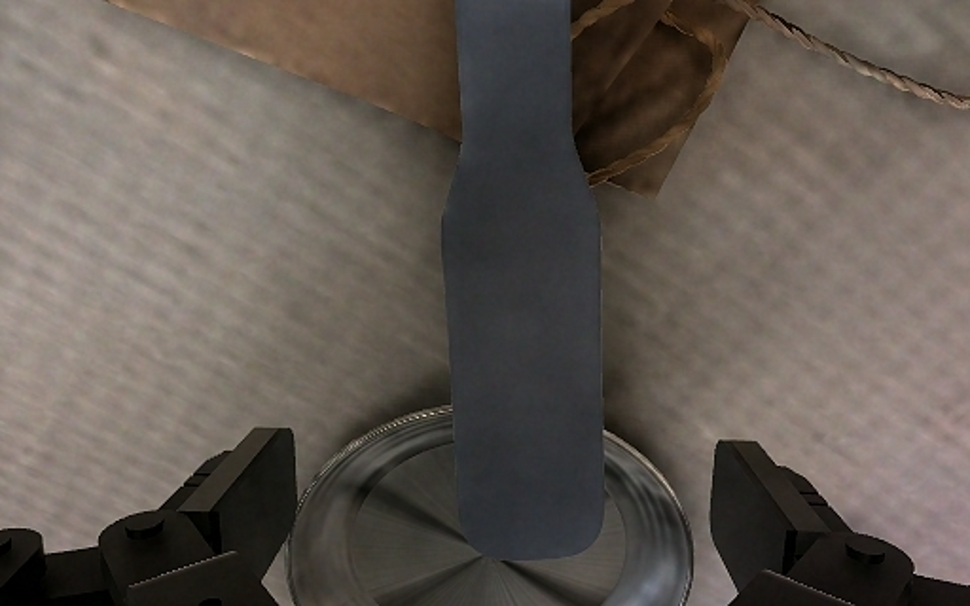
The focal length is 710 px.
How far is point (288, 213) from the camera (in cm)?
19.9
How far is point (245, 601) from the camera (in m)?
0.078
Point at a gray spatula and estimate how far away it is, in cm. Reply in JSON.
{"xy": [508, 383], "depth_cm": 17.4}
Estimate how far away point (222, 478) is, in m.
0.120
